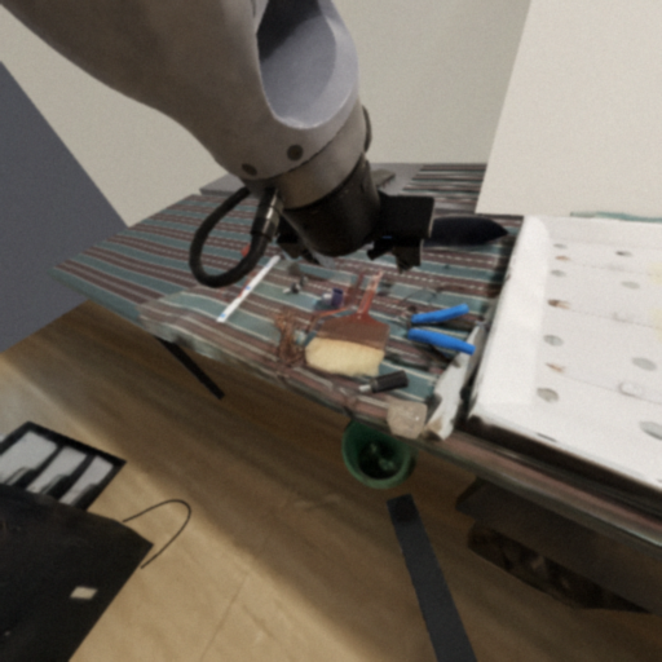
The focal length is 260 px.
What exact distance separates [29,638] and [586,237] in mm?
1571

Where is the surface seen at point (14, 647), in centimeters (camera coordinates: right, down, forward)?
(-80.8, 80.8, 65.4)

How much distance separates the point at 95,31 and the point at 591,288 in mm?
504

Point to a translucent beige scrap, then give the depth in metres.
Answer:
(398, 419), 0.269 metres

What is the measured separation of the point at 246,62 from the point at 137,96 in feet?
0.134

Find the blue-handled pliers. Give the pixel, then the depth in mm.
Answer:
[467,349], 310 mm

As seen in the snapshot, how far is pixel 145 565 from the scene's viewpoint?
93.4cm

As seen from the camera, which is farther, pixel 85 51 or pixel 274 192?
pixel 274 192

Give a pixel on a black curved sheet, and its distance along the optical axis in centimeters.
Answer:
(468, 225), 44.8 centimeters

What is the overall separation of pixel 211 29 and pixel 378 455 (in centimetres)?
118.9

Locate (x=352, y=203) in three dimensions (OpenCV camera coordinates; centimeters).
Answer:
(1.3, -7.9, 15.9)

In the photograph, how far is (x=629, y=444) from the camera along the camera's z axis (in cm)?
22.0

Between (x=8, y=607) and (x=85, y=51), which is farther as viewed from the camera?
(x=8, y=607)

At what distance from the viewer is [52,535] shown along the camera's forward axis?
2.868 ft

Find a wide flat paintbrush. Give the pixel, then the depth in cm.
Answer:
(353,340), 34.8 cm

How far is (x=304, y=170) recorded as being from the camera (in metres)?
0.120

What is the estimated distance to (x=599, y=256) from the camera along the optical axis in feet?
1.284

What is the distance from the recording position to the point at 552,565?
2.288ft

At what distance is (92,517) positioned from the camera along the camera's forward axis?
1044 mm

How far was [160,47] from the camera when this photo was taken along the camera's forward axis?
0.065 meters

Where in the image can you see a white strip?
(232, 308)

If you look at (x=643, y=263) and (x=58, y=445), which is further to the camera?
(x=58, y=445)
